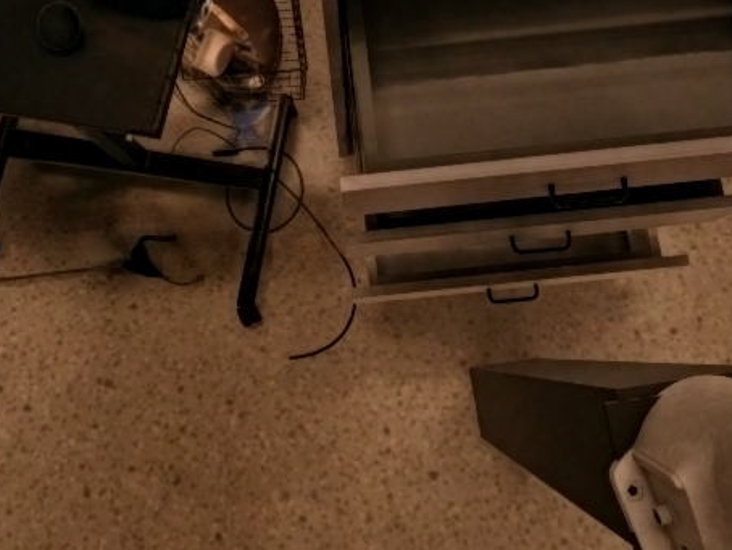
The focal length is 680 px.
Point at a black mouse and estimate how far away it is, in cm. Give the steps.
Pixel: (58, 25)
Edge pixels: (58, 2), (58, 50)
Size in pixels = 50 − 2 = 48 px
True size ≈ 6.7 cm
Depth = focal length × true size / size in pixels = 680 × 6.7 / 48 = 94.9 cm
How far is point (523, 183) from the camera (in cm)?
81.5
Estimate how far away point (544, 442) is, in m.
0.887
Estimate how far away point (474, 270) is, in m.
1.256
